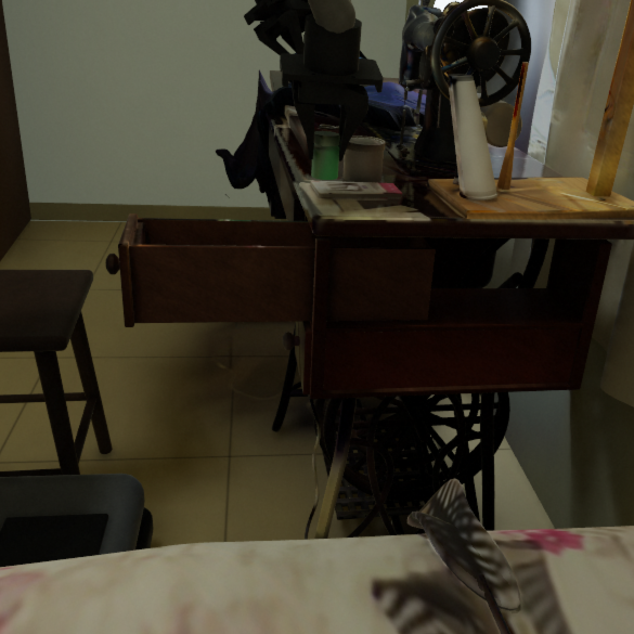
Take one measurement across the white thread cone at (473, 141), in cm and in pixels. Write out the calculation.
Real span: about 14.1 cm
Opposite edges: (466, 74), (479, 200)
Span in pixels = sqrt((479 - 466)^2 + (200 - 74)^2) = 127 px
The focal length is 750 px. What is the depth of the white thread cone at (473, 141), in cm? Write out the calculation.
Depth = focal length * real span / span in pixels = 750 * 14.1 / 127 = 83.3 cm
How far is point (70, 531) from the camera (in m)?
1.120
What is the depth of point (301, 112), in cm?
76.4
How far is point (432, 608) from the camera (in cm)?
37.6
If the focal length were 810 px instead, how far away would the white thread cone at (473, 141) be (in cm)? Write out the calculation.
Depth = focal length * real span / span in pixels = 810 * 14.1 / 127 = 89.9 cm
